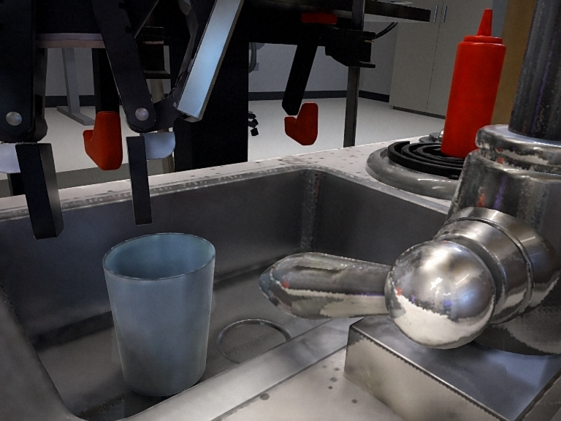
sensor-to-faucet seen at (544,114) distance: 11.3 centimetres
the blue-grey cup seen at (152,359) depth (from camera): 21.0 centimetres
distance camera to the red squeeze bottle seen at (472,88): 32.4 centimetres
